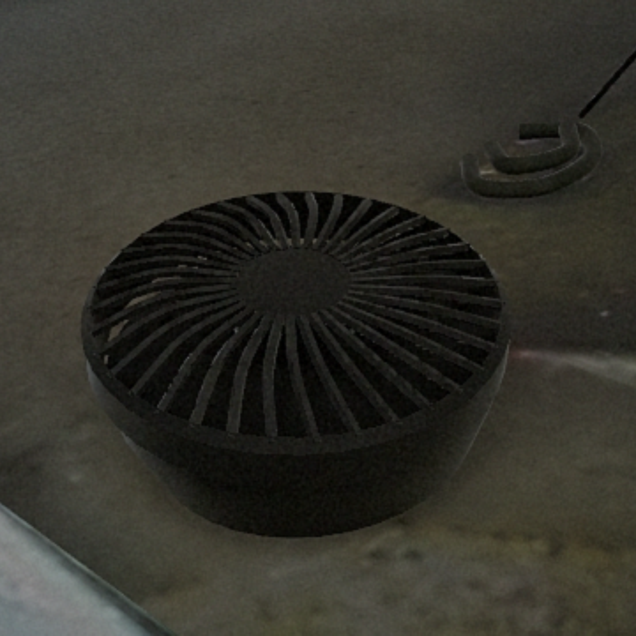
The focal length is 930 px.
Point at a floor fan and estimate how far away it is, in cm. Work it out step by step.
Location: (287, 380)
Opposite edges: (83, 348), (501, 380)
Size in pixels = √((501 - 83)² + (380 - 348)²) = 419 px
True size ≈ 18.7 cm
Distance from the camera = focal length · true size / size in pixels = 930 · 18.7 / 419 = 41.5 cm
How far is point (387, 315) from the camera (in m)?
0.426
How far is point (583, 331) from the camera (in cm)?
53.2
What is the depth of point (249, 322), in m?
0.424
